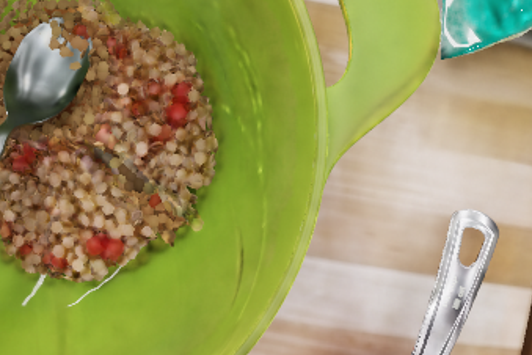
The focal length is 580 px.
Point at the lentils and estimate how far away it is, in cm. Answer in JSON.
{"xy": [137, 109], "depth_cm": 22.0}
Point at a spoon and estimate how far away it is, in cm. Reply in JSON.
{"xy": [32, 76], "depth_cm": 22.0}
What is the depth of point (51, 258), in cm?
21.6
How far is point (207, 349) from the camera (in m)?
0.165
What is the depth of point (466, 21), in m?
0.213
